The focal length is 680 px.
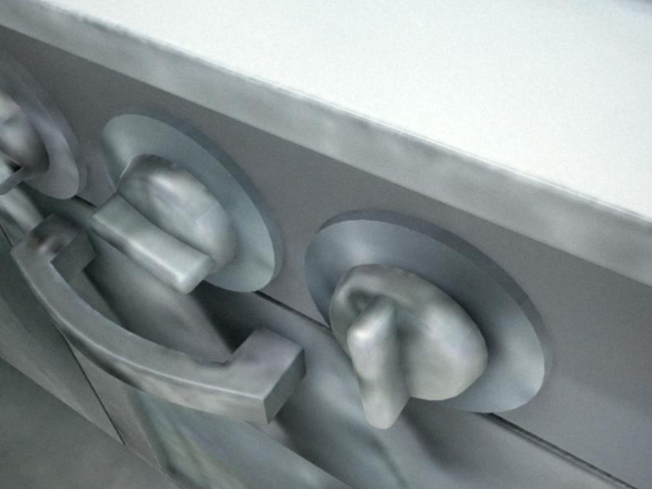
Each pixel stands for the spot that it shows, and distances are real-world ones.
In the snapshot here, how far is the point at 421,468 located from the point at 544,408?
68 millimetres

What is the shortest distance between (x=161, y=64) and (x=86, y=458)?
0.489 metres

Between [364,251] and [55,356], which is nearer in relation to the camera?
[364,251]

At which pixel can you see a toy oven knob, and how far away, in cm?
[414, 336], 14.0 cm

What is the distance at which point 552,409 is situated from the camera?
153 mm

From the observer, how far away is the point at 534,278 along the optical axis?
129 mm

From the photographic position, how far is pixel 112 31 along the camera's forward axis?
0.440 feet

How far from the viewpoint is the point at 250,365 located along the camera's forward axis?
19.8 cm

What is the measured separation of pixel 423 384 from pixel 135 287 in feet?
0.441

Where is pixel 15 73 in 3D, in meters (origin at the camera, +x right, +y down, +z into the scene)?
(-0.086, -0.047, 0.184)

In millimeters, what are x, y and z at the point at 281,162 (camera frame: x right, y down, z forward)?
(-10, -18, 149)

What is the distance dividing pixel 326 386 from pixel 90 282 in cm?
11.8

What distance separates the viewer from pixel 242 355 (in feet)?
0.658

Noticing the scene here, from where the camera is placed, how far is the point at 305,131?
12.1 centimetres

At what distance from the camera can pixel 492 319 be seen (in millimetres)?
137

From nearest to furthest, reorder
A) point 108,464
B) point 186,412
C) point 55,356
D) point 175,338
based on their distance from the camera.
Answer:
1. point 175,338
2. point 186,412
3. point 55,356
4. point 108,464

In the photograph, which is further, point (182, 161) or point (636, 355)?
point (182, 161)

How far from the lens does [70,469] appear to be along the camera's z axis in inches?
21.12
